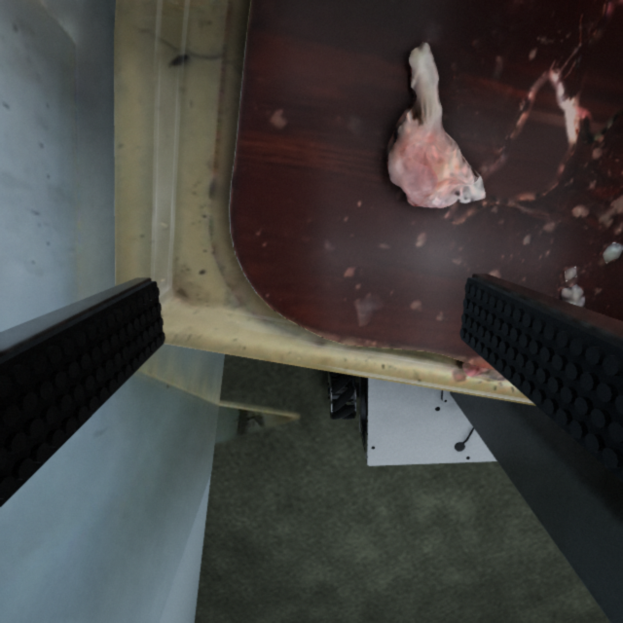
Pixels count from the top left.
1. What is the remaining forward travel for the fingers to reach the point at (143, 225)? A rough figure will do.
14 centimeters
2. Sideways adjustment for the point at (143, 225)? A rough figure will do.
Left: 11 centimeters
3. To aim the TCP right at the point at (143, 225), is that up or down in the image?
Up
4. If you want to line up with the point at (367, 28), is it a left or a right move?
Right
5. The point at (242, 262) within 8 centimeters of the fingers' ends? (yes/no)
No
